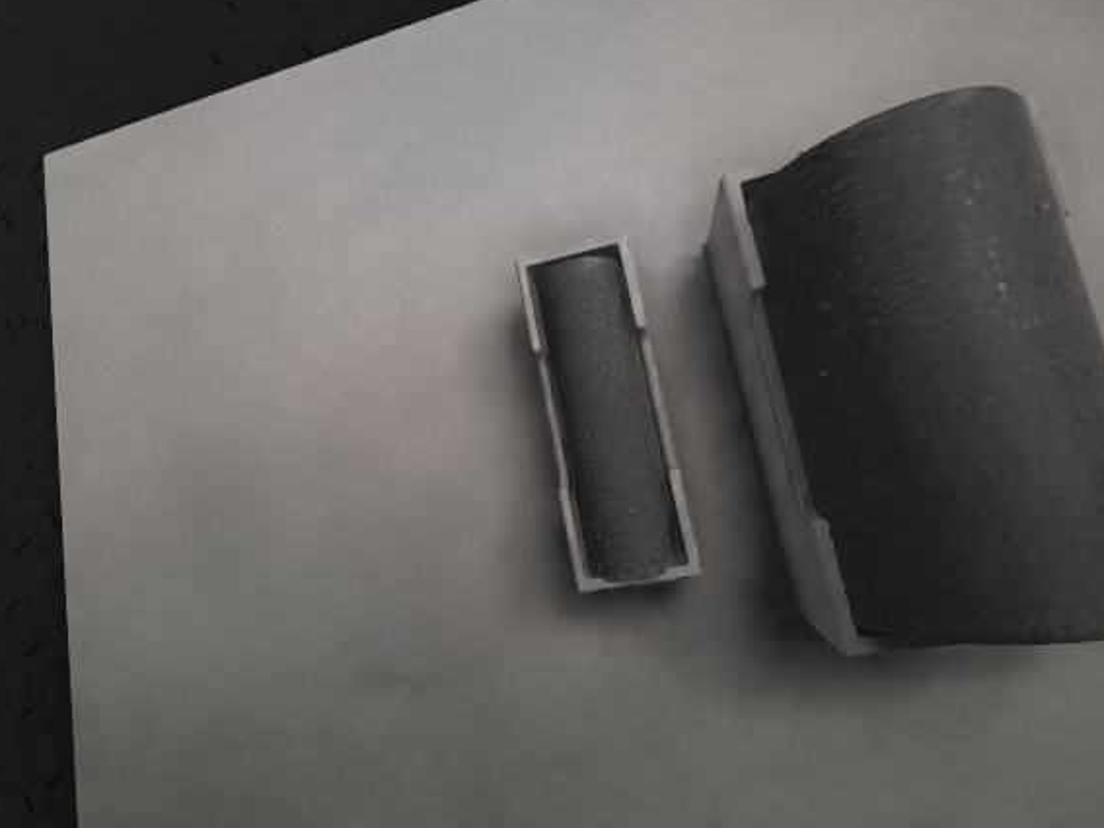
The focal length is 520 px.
> How much jaw opening does the thin grey rod at <604, 447> require?
0.014 m
> Give an estimate of the overall length of the thin grey rod at <604, 447>.
0.050 m
> Which one is farther, camera-wise: the thin grey rod at <604, 447> or the large grey cylinder at <986, 536>?
the thin grey rod
